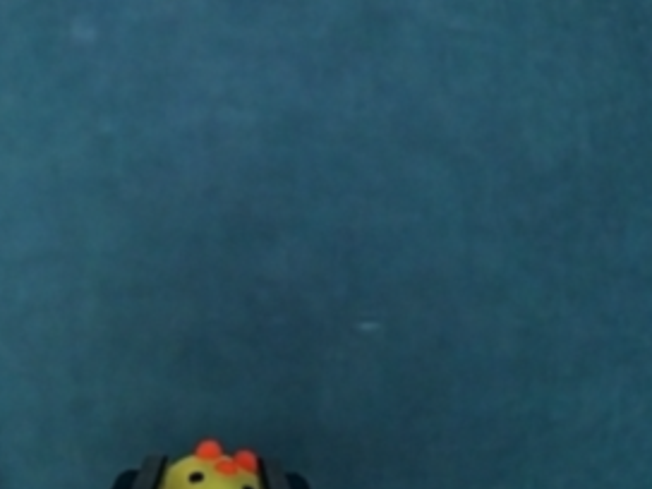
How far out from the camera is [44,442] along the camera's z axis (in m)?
0.189

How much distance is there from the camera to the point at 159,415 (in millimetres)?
200

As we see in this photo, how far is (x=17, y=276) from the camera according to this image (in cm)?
19.0

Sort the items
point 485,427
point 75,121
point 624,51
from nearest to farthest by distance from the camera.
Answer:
1. point 75,121
2. point 485,427
3. point 624,51

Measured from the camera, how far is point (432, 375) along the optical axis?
223mm

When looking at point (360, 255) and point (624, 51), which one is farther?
point (624, 51)

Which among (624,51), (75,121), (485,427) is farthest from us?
(624,51)

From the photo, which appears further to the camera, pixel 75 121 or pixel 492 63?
pixel 492 63

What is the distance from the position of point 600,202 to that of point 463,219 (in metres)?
0.083

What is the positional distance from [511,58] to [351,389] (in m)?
0.174

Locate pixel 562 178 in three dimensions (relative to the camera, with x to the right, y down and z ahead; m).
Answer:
(0.117, -0.034, 0.239)

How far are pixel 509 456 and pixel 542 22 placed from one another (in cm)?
21.7

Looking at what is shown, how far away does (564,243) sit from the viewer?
0.238 meters

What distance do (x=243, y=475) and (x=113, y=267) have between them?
108mm

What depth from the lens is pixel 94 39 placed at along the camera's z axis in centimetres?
19.9

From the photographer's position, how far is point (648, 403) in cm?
25.0

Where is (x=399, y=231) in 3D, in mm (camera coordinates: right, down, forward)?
(31, -6, 222)

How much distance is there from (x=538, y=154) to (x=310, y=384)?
5.97 inches

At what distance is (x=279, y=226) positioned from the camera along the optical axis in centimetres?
21.2

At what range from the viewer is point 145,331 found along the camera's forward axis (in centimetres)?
20.0

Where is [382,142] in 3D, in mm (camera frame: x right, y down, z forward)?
(25, -44, 221)

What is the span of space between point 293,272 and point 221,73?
89mm
